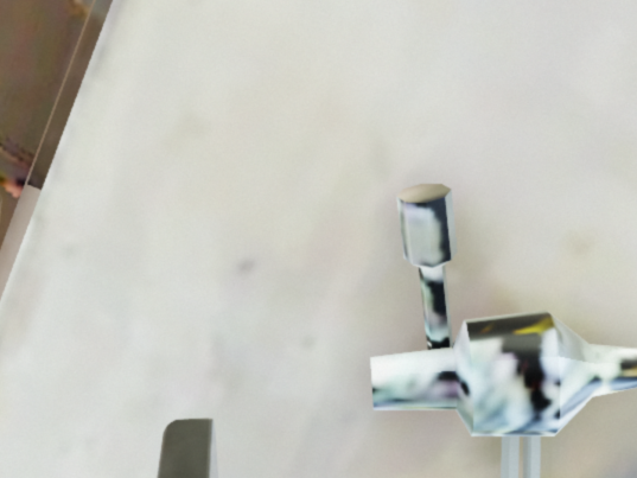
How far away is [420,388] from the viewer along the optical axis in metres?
0.229

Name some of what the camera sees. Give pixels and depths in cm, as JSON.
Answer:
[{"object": "small chrome fitting", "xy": [505, 355], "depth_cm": 22.4}]

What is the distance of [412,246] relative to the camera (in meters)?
0.228

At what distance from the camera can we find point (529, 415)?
0.225 meters

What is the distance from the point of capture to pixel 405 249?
231 millimetres

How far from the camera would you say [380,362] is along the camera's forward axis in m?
0.232

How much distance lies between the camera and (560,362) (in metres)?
0.223

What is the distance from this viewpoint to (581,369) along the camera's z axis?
0.227 meters

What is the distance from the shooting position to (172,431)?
153mm
